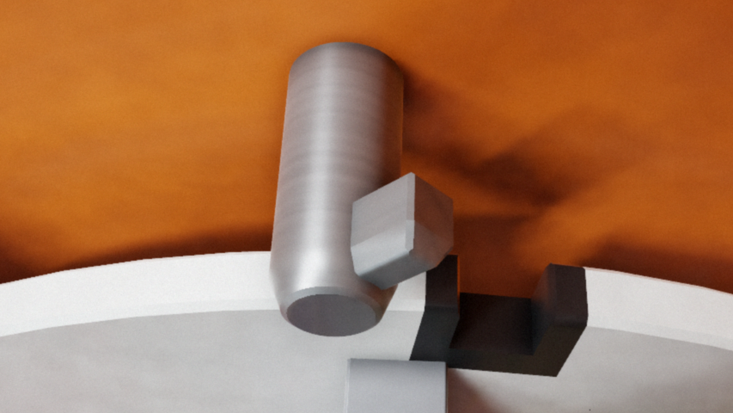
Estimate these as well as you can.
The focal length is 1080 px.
<question>Could you check if the point at [502, 318] is closer to the camera than 10 centimeters? (Y/N)</question>
<answer>Y</answer>
<question>Is the point at [485, 63] nearer than 3.9 centimeters to the camera or not? (Y/N)</question>
<answer>N</answer>
<question>Between the point at [485, 63] and the point at [28, 361], how far is it? Reply in plain English.</question>
<answer>A string stretched from the point at [28, 361] to the point at [485, 63] would measure 4.5 centimeters.</answer>
<question>For this image, is the point at [470, 274] less than 7 centimeters away from the camera? (Y/N)</question>
<answer>N</answer>
<question>What's the camera's distance to the point at [322, 388]? Reply in plain English.</question>
<answer>The camera is separated from the point at [322, 388] by 9.1 centimeters.</answer>
